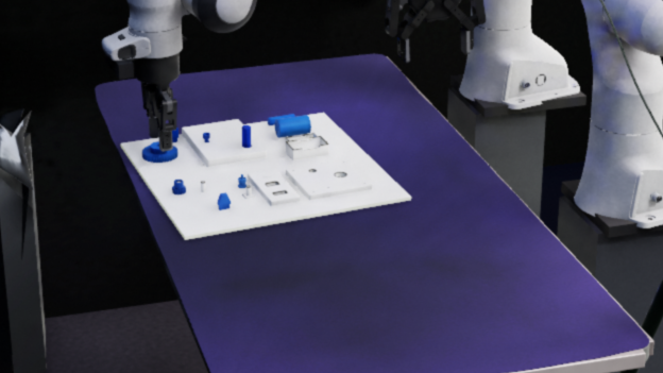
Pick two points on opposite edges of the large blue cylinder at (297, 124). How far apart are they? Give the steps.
Real span ≈ 6.4 cm
Edges: (275, 128), (311, 123)
Span in the image = √((311 - 275)² + (128 - 123)²) = 36 px
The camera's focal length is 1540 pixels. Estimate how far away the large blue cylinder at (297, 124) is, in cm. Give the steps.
Distance from the camera = focal length × real span / span in the image = 1540 × 6.4 / 36 = 273.8 cm
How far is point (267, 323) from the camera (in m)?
2.14
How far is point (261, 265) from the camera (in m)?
2.30
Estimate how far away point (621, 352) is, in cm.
206.3
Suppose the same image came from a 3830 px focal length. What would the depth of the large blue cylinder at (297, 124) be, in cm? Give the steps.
Distance from the camera = focal length × real span / span in the image = 3830 × 6.4 / 36 = 680.9 cm
